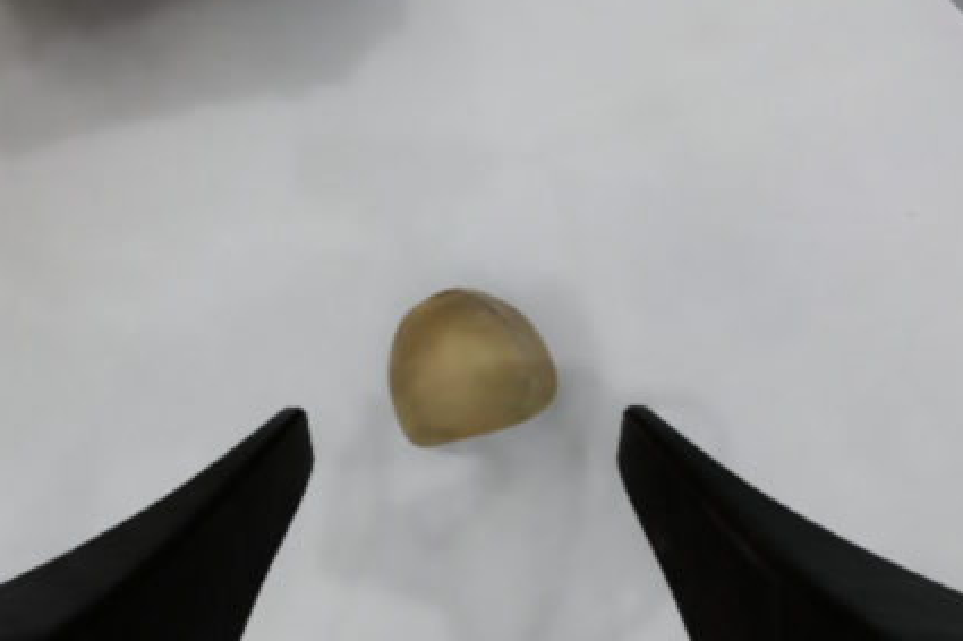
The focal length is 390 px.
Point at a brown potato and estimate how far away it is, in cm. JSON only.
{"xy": [449, 365], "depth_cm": 11.7}
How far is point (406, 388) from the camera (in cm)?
12.4
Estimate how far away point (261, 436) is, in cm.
9.5
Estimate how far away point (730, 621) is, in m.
0.07
